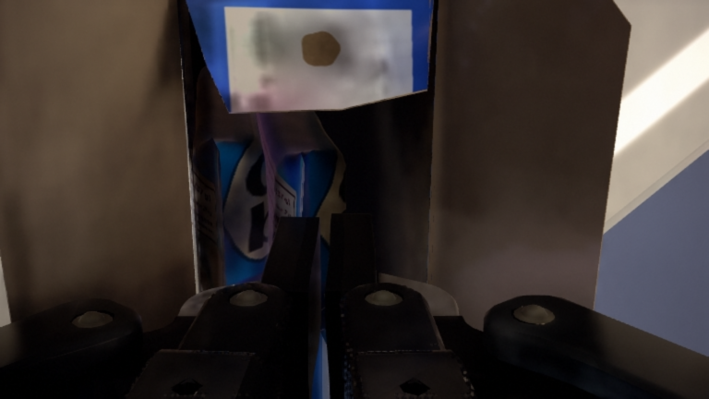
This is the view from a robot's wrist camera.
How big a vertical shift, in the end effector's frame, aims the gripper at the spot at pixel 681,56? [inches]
0.8 up

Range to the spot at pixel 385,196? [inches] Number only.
7.3

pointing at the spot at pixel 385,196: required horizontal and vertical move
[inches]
0.5 to the right; 0.1 up

